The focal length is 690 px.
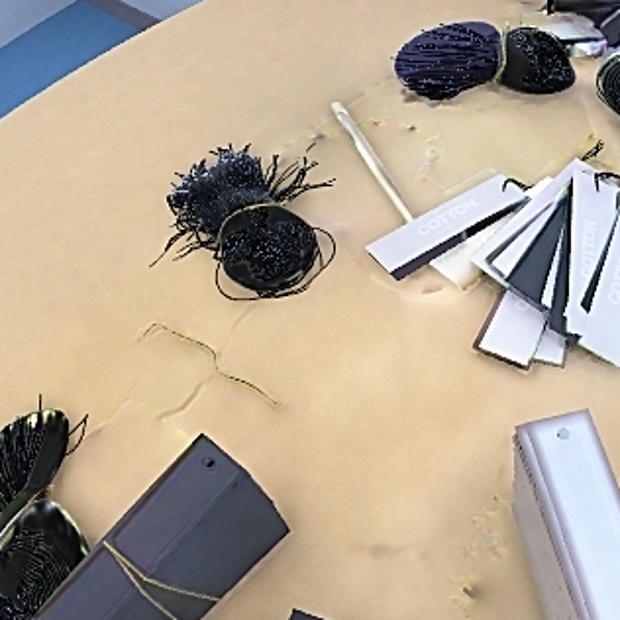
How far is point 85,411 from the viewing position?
45.6cm

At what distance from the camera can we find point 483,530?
359 millimetres

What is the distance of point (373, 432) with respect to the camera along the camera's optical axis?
40.8 centimetres

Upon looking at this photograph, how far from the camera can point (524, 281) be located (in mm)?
439

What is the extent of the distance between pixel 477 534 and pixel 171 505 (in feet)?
0.548

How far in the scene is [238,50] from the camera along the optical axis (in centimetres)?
70.4

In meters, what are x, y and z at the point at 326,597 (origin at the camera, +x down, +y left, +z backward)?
(0.154, -0.007, -0.352)

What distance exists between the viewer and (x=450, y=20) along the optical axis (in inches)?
26.99

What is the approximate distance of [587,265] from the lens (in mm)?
439

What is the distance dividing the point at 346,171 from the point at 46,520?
341 mm

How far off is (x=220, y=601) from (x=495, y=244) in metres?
0.293

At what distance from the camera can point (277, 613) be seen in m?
0.351

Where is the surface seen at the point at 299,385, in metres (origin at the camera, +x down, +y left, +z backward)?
(0.047, 0.007, -0.437)

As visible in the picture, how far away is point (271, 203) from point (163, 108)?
8.35 inches

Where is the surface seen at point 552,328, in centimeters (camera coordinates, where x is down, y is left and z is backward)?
(0.9, -15.0, -41.7)

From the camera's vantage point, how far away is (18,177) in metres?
0.641
